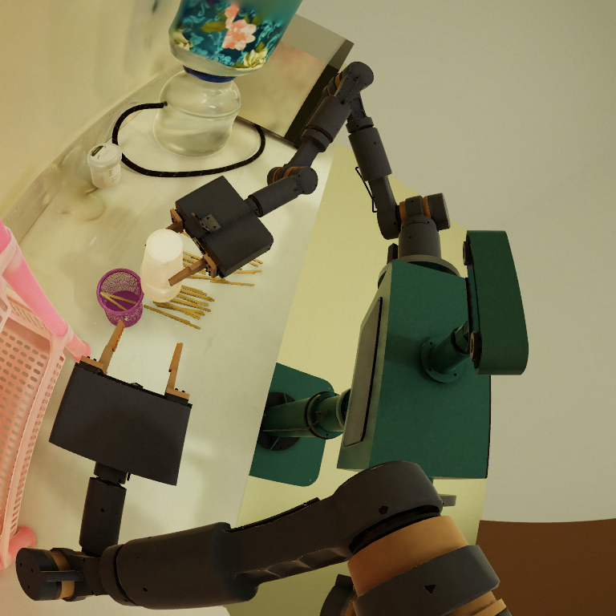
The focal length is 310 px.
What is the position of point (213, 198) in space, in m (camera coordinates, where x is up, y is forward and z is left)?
(0.165, 0.431, 0.142)

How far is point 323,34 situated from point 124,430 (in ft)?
4.365

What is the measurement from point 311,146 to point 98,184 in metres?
0.528

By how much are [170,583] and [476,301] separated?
0.315 metres

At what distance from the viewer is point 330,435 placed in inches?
32.58

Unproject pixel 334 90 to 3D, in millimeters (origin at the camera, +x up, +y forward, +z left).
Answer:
(499, 585, -62)

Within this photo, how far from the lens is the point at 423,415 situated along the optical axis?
0.360 meters

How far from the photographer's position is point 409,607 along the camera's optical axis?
8.0 centimetres

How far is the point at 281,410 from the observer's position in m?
1.040

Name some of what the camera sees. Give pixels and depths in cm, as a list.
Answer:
- black braided hose (175, 175): 71.8 cm
- pink basket rack (35, 300): 25.7 cm

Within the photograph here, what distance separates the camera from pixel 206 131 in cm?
70.4

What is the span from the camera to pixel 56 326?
0.334 metres

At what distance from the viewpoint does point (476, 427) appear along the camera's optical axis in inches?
13.87

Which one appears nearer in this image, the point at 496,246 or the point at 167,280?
the point at 496,246

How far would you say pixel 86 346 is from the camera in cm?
48.1

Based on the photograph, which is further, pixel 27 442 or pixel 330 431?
pixel 330 431

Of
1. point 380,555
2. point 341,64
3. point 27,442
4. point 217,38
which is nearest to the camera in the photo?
point 380,555

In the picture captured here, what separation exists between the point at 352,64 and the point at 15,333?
2.810 ft
